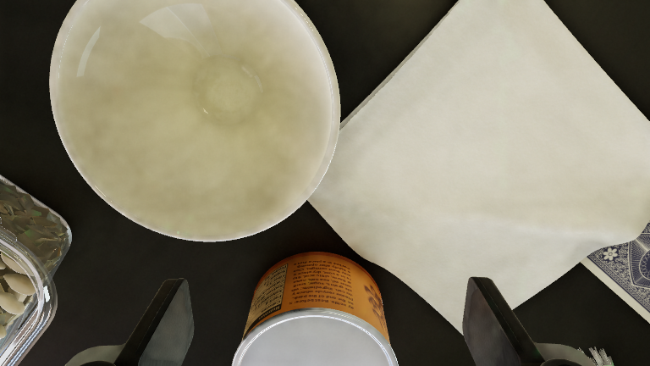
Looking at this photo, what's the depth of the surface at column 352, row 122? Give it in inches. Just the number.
9.1

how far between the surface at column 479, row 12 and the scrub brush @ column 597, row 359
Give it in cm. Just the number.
23.5

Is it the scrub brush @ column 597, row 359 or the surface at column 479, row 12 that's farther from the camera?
scrub brush @ column 597, row 359

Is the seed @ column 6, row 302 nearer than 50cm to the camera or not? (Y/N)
Y

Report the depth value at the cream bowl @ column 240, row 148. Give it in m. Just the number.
0.225

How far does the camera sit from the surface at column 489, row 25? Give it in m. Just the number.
0.216

